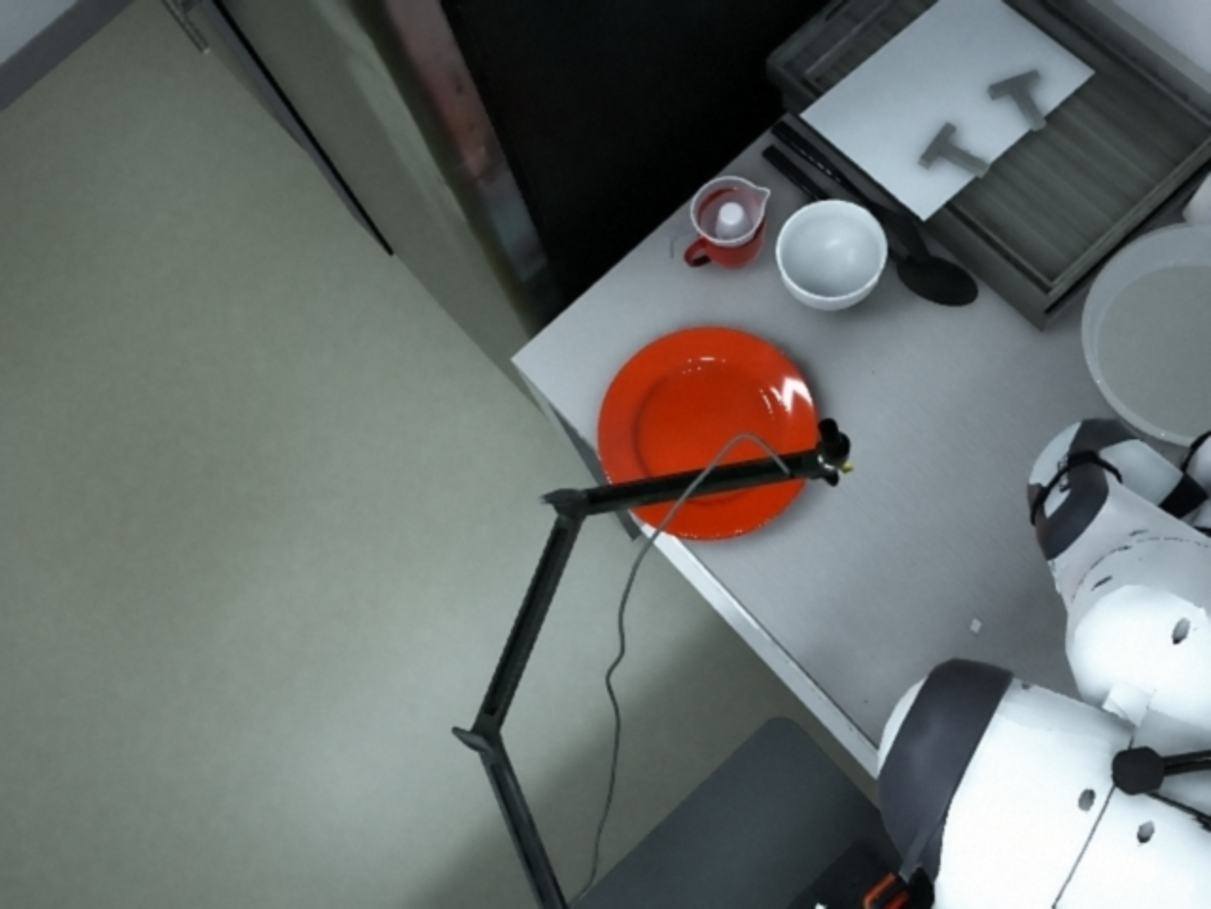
> I want to know how far the white bowl at pixel (850,260) is from the black cooking utensil at pixel (899,228). (Unit: cm) No need to be exact.
about 7 cm
> Can you measure the clear measuring cup at pixel (752,197) to the grey tray at pixel (1034,298)? (Unit: cm) No need to be exact.
about 35 cm
> So how far is the red mug at pixel (735,260) from the white board at pixel (903,108)? (Unit: cm) No need to be exact.
about 27 cm
> Report the depth value at the red mug at pixel (735,260). (Unit: cm) No need to be exact.
about 149 cm
